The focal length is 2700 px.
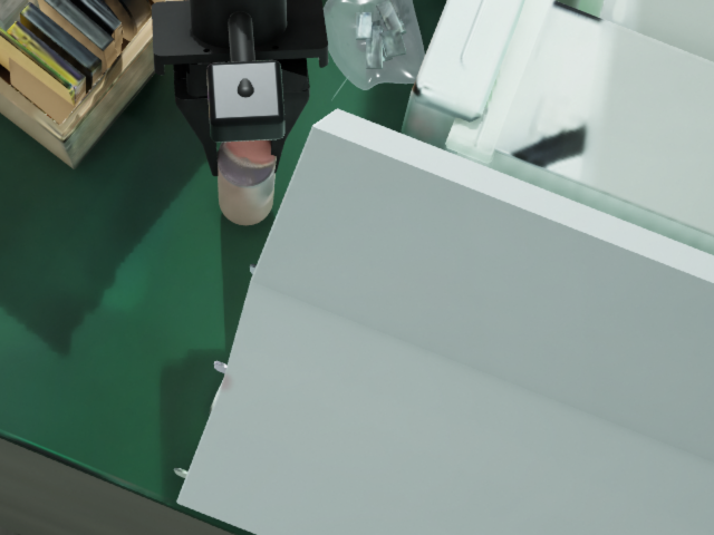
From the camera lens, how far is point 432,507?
1620 millimetres

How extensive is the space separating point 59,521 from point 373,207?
0.999 m

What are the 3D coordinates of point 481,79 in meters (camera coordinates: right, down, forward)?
(0.074, -0.112, 1.602)

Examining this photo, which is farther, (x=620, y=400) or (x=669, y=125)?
(x=669, y=125)

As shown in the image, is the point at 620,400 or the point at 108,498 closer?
the point at 620,400

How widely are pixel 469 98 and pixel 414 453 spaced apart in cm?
21.3

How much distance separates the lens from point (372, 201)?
4.628ft

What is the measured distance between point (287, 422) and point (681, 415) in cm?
24.8

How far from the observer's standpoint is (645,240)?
136.6cm

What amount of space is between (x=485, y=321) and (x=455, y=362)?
0.060m

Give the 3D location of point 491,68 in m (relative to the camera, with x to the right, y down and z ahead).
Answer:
(0.080, -0.119, 1.604)

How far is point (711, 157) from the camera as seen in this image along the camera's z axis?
1609mm

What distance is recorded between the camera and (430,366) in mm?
1540

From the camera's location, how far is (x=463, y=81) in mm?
1601

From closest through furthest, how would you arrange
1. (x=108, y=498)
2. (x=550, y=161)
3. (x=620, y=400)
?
(x=620, y=400) < (x=550, y=161) < (x=108, y=498)

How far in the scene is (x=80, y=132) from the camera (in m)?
1.695

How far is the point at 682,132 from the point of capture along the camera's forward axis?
1610 millimetres

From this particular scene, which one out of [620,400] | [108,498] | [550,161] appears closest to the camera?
[620,400]

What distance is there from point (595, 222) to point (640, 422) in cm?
19.3

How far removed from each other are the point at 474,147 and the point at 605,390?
18.6 cm

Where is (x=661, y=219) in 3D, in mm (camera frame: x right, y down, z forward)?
(182, -29, 1612)

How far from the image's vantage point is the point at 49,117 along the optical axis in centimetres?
167.4
